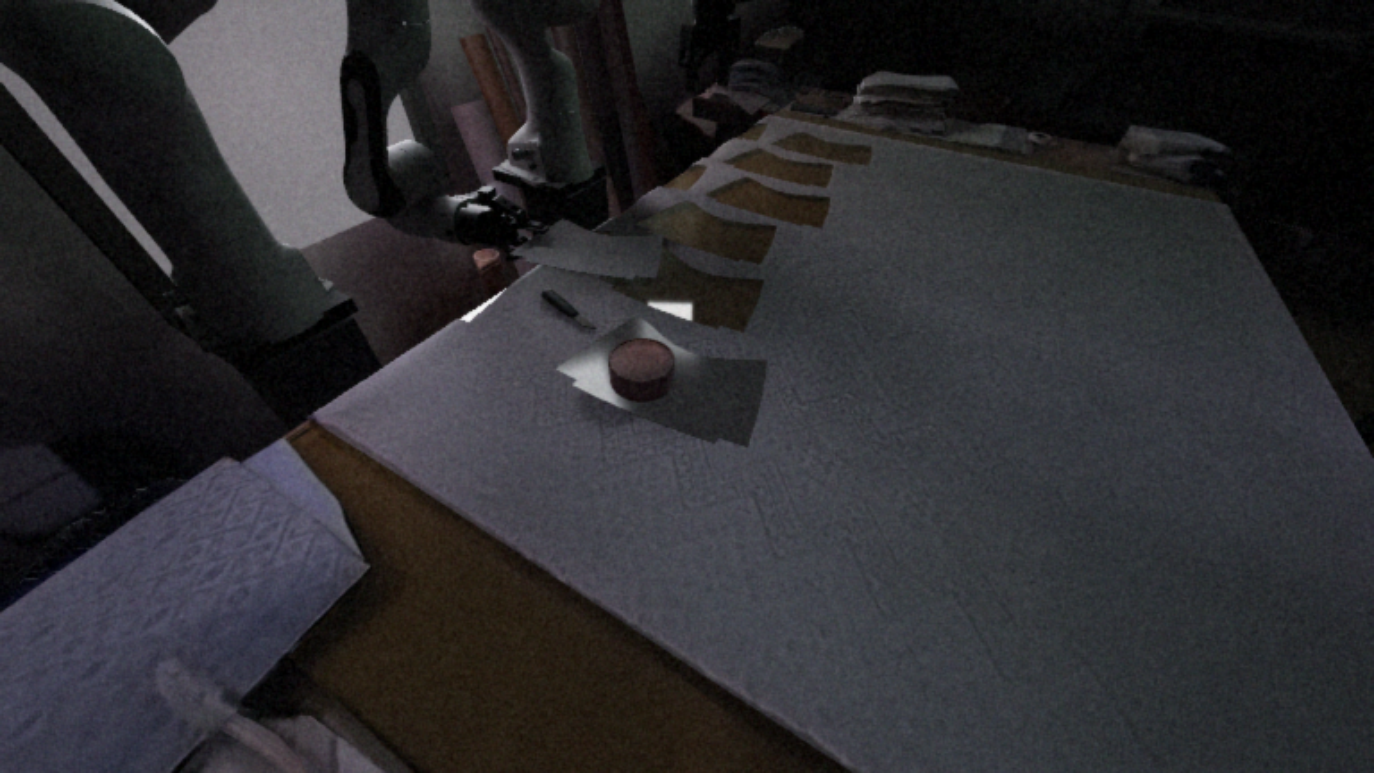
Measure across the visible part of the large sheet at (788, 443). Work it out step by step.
Actual size: about 129.2 cm
Endpoints: (350, 443), (1365, 443)
Apparent size = 1365 - 350 = 1015 px
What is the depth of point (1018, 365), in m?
0.710
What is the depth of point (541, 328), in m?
0.738
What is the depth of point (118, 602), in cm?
43.5
